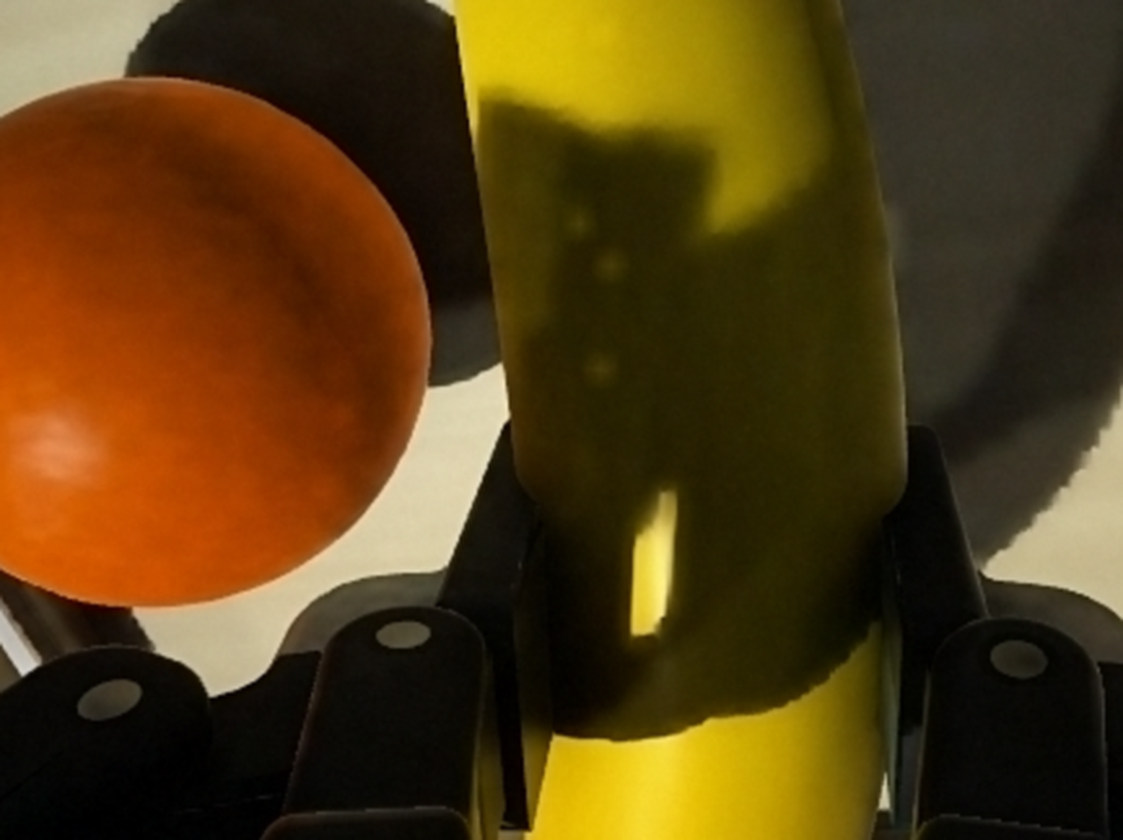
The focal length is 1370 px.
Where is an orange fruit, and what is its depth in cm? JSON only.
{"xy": [94, 291], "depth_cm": 15.6}
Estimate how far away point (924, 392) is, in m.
0.211
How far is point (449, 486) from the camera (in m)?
0.241
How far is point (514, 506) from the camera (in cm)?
12.1
